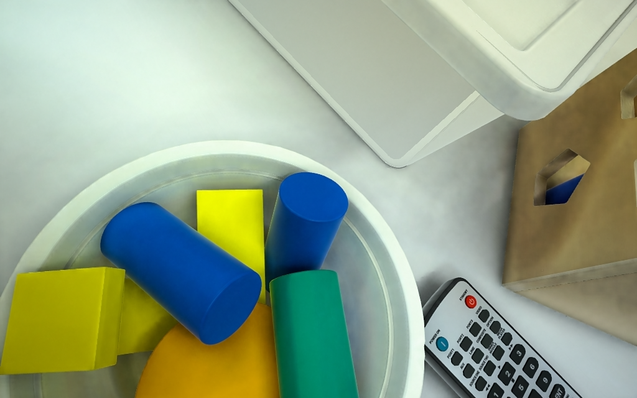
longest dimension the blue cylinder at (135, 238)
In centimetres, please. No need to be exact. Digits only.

7

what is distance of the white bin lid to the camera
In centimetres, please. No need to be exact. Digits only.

14

